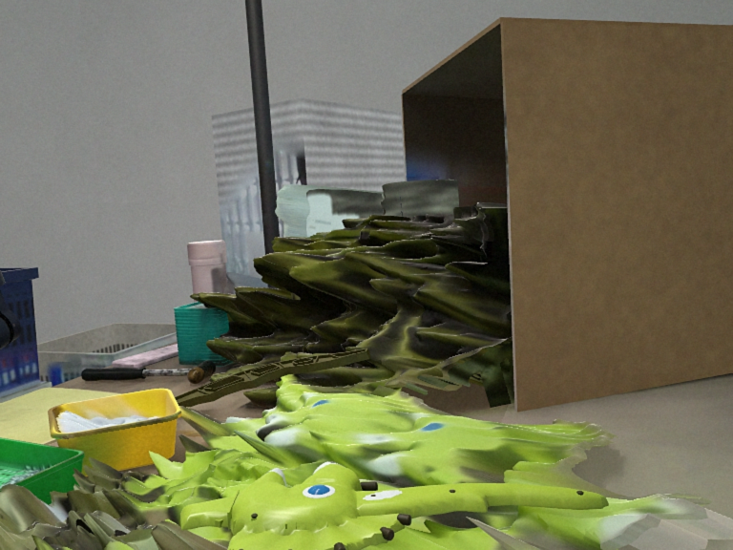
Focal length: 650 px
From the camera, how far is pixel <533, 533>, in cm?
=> 41.0
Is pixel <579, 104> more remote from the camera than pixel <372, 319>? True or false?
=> False
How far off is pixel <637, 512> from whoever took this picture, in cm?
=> 40.4
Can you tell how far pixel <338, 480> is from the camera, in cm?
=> 43.6
